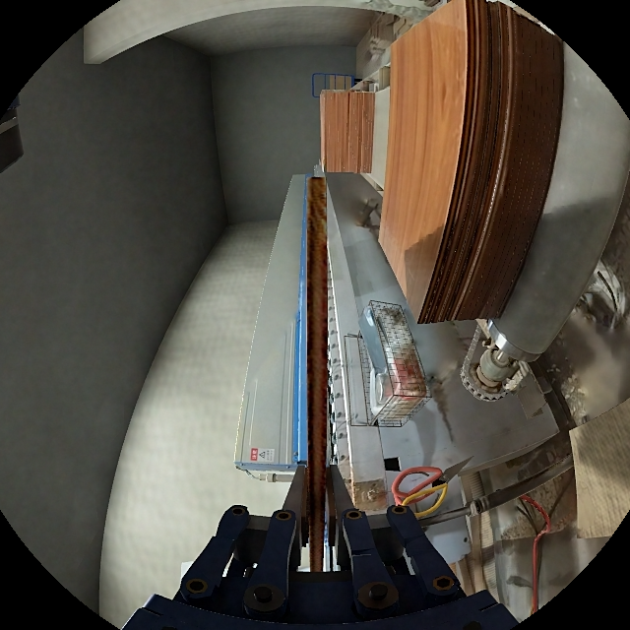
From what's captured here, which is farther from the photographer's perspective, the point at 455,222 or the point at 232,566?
the point at 455,222

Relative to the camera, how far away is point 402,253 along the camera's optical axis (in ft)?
1.119

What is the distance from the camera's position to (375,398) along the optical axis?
1.694ft

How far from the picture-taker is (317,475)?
0.353 ft

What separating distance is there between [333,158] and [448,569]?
1145 millimetres

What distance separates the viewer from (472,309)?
27.7cm

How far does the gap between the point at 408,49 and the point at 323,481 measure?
43.8 centimetres

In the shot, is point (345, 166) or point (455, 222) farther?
point (345, 166)

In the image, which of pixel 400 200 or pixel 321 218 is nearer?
pixel 321 218

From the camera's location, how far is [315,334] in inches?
4.20

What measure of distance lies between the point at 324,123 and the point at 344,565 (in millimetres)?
1151

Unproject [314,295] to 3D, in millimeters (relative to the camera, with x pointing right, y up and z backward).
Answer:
(0, 8, -106)

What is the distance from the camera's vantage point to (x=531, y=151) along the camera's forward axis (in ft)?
0.475

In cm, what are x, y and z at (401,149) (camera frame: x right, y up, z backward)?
(12.0, 23.1, -28.9)

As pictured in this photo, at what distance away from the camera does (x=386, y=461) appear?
0.538 meters

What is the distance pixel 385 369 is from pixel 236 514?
47.9cm

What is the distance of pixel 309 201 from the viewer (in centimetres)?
10.6
